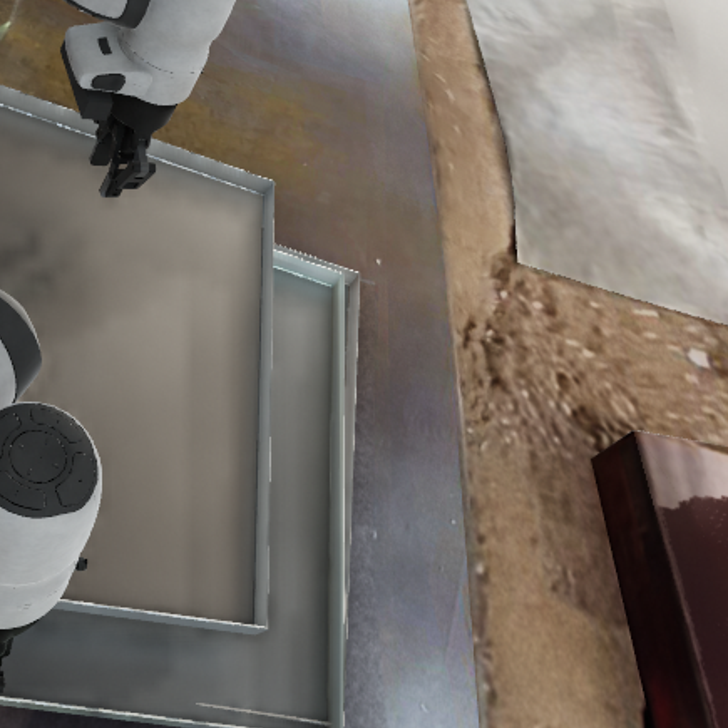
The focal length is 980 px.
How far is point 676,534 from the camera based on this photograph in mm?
1288

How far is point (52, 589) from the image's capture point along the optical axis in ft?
2.085

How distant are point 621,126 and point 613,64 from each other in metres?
0.193

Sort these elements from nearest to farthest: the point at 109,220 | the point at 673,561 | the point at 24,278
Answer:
the point at 24,278 → the point at 109,220 → the point at 673,561

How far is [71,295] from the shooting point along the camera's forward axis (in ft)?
3.603

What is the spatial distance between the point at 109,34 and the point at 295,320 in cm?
45.5

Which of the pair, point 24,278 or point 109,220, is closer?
point 24,278

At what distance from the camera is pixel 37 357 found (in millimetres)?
650

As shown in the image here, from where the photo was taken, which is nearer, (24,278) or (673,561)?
(24,278)

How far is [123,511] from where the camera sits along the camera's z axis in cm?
100.0

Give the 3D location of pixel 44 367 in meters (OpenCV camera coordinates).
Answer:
(-0.339, 0.002, 1.037)

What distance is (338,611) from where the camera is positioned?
1077 millimetres

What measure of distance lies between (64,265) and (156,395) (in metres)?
0.186

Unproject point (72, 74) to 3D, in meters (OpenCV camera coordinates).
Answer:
(-0.291, -0.290, 0.972)

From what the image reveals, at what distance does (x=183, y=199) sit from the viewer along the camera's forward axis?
49.44 inches

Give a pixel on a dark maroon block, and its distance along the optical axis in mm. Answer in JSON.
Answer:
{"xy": [676, 512], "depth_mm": 1310}

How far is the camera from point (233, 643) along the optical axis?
1.021 m

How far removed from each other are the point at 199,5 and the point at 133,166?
8.15 inches
